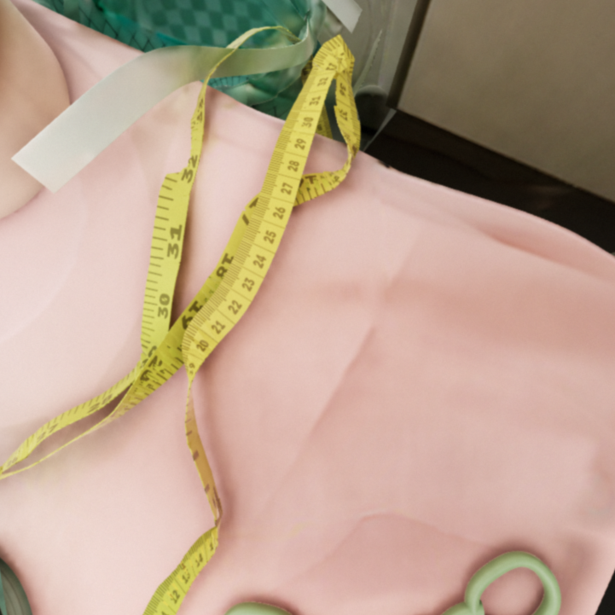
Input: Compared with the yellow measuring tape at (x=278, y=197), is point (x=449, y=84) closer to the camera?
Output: No
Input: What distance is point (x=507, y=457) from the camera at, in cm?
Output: 15.7 cm
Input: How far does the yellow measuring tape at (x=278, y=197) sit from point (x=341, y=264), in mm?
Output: 38 mm
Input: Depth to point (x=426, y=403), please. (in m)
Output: 0.163 m
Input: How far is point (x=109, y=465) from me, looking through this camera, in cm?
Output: 16.7 cm
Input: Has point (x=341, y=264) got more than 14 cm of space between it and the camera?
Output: Yes
